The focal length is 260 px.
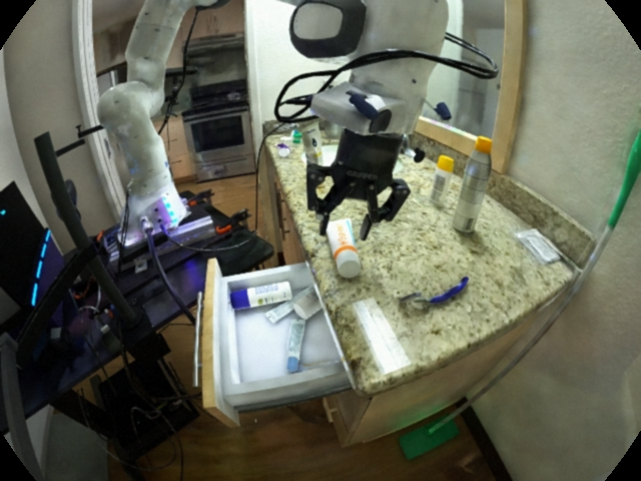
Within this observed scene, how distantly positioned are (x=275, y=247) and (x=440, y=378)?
126.4cm

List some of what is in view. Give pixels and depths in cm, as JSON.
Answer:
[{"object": "clear plastic packet", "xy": [532, 241], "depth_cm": 43.2}, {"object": "blue razor", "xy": [455, 290], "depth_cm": 33.3}, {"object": "grey spray can", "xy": [474, 192], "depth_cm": 42.0}, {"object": "small white bottle", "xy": [442, 180], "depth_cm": 53.1}]

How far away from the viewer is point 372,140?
0.25 meters

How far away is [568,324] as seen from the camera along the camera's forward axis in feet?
1.30

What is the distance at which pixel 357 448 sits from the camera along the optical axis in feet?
2.49

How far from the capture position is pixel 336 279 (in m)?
0.38

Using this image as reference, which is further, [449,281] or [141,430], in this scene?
[141,430]

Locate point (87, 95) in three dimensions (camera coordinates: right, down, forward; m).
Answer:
(-1.147, -0.713, 0.742)

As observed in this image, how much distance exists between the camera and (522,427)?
0.49 meters

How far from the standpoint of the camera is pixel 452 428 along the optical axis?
2.481ft

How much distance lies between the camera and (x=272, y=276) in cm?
49.6

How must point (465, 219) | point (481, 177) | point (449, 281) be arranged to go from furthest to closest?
point (465, 219), point (481, 177), point (449, 281)

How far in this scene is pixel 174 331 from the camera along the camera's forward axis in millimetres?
1200

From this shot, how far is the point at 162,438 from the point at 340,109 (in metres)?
1.23

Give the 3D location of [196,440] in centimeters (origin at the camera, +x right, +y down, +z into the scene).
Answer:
(-51.2, 82.8, 74.8)

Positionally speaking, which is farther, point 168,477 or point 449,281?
point 168,477

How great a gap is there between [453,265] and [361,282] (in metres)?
0.17

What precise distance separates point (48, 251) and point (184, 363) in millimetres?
837
